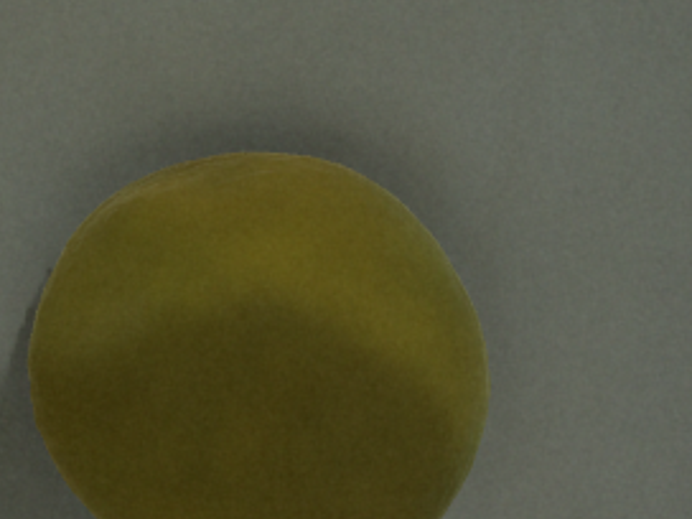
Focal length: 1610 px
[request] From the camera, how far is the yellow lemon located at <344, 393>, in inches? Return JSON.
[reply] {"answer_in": 8.9}
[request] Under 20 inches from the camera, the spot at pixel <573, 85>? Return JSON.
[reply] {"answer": true}
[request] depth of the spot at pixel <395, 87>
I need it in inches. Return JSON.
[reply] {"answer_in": 10.5}
